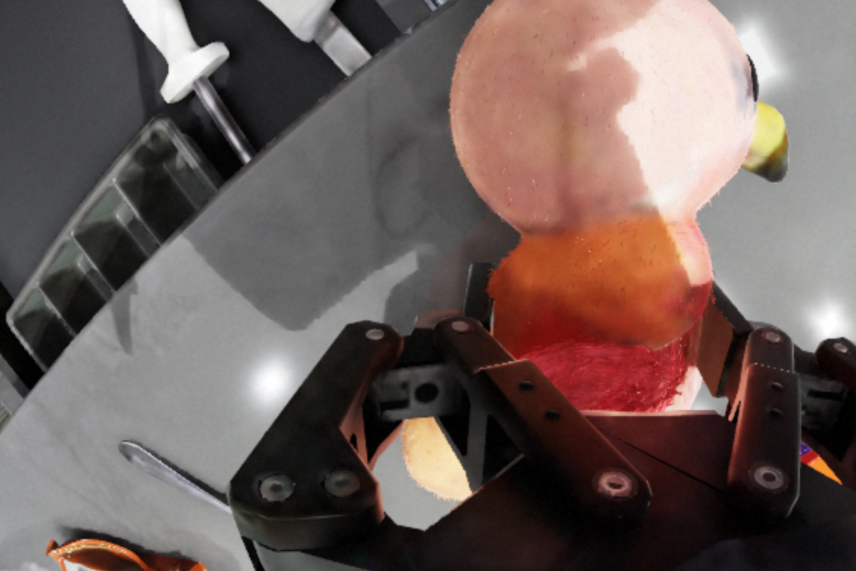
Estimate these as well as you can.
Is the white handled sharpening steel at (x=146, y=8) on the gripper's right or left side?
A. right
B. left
B

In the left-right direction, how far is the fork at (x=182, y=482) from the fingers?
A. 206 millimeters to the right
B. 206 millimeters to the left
B

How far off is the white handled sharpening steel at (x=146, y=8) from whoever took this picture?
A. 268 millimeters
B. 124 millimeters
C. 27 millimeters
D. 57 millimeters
A

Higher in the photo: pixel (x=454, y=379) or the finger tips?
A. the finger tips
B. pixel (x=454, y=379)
A

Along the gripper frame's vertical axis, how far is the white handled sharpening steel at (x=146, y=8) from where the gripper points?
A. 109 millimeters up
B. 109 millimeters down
A

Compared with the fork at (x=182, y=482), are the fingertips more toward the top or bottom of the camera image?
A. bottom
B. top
B

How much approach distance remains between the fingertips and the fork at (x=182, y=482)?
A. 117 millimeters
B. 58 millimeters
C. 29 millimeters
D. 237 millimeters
C

